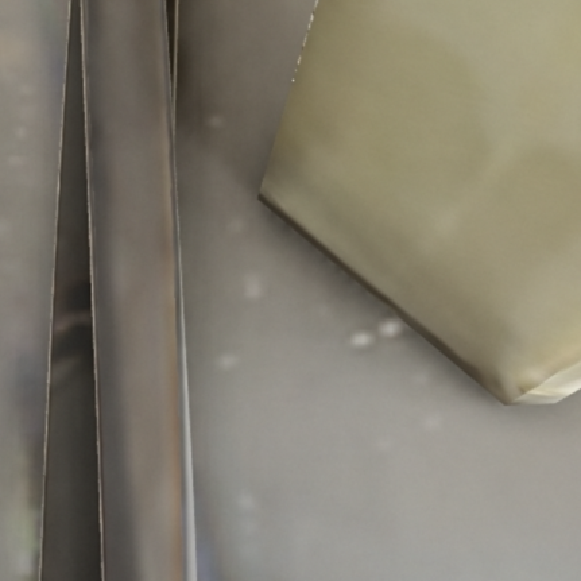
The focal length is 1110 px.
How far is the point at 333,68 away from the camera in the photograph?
15.5 centimetres

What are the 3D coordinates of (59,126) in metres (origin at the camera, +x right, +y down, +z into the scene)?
(-0.046, -0.032, 0.224)

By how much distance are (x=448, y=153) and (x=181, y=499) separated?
0.063 metres

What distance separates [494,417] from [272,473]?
1.74 inches

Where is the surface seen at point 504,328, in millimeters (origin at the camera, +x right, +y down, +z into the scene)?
(35, 7, 185)

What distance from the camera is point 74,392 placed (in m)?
0.199

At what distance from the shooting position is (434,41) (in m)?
0.133

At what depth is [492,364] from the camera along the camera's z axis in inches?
7.97

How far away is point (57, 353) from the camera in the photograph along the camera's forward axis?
201 millimetres

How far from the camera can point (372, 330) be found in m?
0.218

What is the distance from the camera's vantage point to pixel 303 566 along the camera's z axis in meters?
0.206

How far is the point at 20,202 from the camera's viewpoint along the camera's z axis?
0.719ft

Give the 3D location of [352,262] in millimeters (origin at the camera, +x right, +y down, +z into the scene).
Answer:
(11, -5, 212)

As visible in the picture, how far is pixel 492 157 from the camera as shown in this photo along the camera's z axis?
0.145 m

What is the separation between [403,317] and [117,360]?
0.066 m
